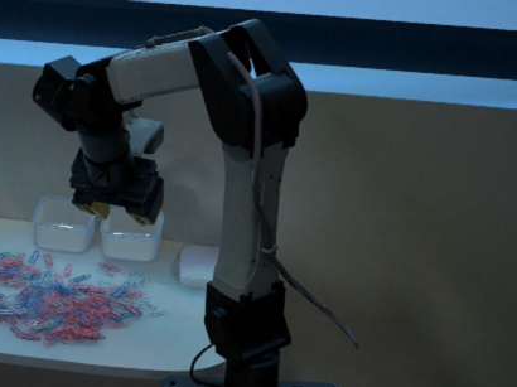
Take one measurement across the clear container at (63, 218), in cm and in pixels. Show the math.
Actual size ≈ 8.2 cm
Edge pixels: (31, 220), (94, 228)
Size in the image = √((94 - 31)² + (228 - 220)²) = 64 px
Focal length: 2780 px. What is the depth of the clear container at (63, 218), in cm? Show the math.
Distance from the camera = focal length · actual size / size in the image = 2780 · 8.2 / 64 = 356.2 cm
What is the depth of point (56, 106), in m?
3.288
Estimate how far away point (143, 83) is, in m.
3.151
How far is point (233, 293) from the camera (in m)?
3.130
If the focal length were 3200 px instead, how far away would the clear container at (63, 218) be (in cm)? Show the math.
Distance from the camera = focal length · actual size / size in the image = 3200 · 8.2 / 64 = 410.0 cm
